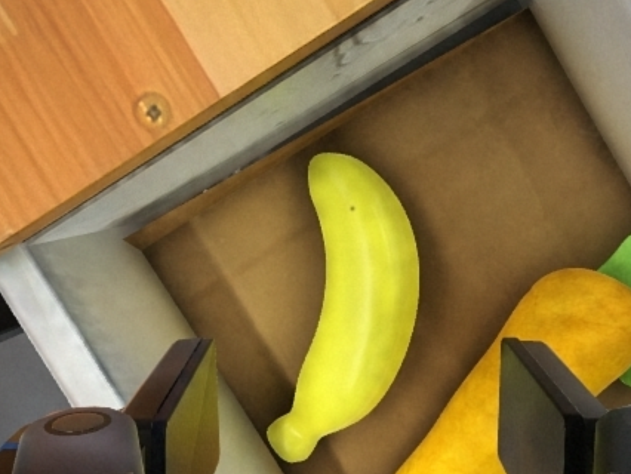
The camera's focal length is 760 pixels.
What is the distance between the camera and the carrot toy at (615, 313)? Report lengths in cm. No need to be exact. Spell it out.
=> twenty-one centimetres
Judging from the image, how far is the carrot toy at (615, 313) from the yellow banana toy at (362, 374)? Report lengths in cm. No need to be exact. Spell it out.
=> seven centimetres
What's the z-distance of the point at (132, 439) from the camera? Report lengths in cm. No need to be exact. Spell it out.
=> eight centimetres
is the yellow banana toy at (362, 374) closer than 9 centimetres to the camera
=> no
